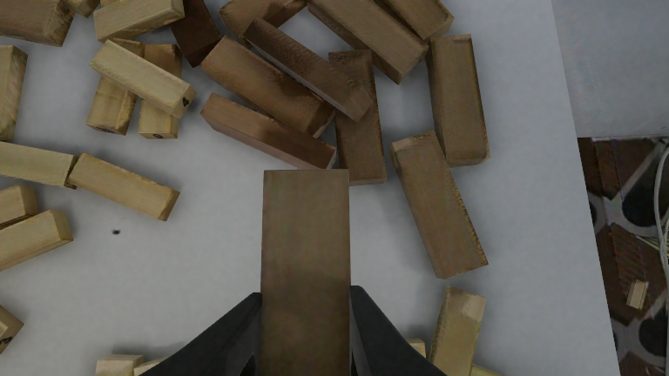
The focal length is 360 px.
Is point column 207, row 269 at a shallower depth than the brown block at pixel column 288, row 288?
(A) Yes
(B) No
B
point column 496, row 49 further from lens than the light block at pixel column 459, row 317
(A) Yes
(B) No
A
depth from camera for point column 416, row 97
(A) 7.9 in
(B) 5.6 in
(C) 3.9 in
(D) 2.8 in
A
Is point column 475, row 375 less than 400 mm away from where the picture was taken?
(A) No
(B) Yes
B
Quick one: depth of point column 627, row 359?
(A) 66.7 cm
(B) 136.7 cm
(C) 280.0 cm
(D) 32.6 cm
A
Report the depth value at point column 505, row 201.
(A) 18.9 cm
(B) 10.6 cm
A
